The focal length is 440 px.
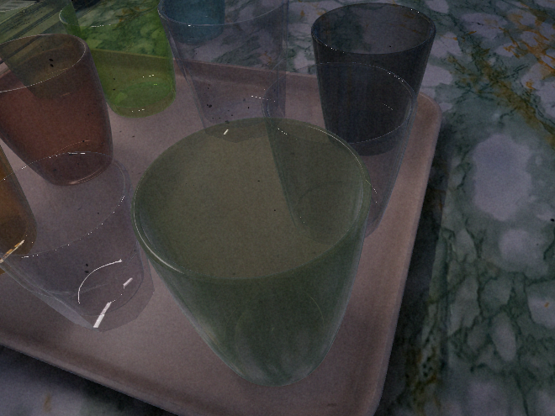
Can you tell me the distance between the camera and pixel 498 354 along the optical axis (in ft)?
0.647

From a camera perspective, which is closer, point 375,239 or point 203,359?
point 203,359

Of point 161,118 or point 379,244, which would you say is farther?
point 161,118

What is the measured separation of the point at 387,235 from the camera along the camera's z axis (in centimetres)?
24.8

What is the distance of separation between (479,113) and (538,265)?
0.143 metres

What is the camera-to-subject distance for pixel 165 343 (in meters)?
0.213

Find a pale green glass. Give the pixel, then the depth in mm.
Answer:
(255,263), 216 mm

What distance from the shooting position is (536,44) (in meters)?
0.394

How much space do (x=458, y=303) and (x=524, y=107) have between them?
7.66 inches

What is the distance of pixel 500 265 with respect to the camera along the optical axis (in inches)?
9.09

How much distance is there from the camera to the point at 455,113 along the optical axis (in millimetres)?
330

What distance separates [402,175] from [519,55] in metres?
0.205

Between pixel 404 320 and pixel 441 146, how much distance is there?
0.144 metres

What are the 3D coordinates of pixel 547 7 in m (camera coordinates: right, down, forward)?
(0.281, -0.209, 0.447)

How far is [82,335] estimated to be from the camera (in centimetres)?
22.0

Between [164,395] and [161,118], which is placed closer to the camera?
[164,395]

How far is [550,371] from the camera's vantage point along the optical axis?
0.190m

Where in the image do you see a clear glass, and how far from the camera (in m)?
[17,224], 0.202 m

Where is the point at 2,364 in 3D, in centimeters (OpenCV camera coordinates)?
(-13.4, 7.6, 21.6)
